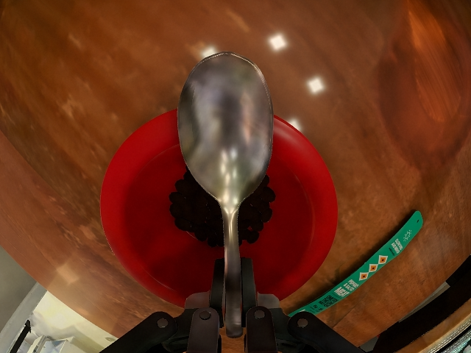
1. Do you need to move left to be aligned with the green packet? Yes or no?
No.
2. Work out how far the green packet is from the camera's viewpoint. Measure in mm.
189 mm.
